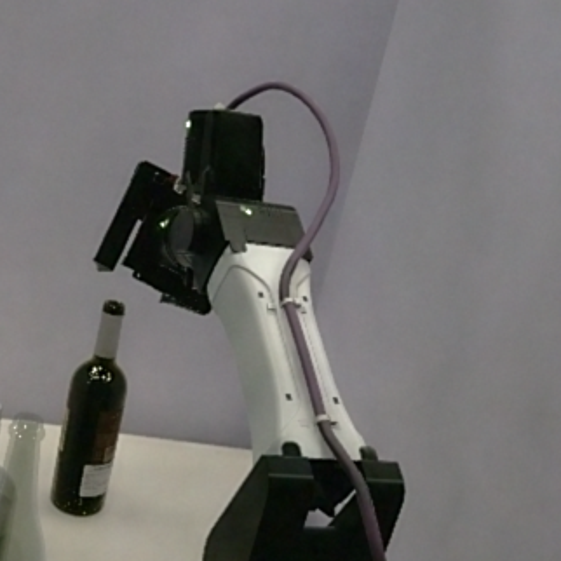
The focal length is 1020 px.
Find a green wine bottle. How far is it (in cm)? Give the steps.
Location: (75, 497)
Edges: (73, 515), (116, 299)
Apparent size = √((116 − 73)² + (515 − 299)²) = 220 px
Physical size ≈ 29.1 cm
Depth = focal length × physical size / apparent size = 1020 × 29.1 / 220 = 134.9 cm
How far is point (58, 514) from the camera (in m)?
1.346
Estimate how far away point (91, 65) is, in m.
1.383
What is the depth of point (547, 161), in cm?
97.1
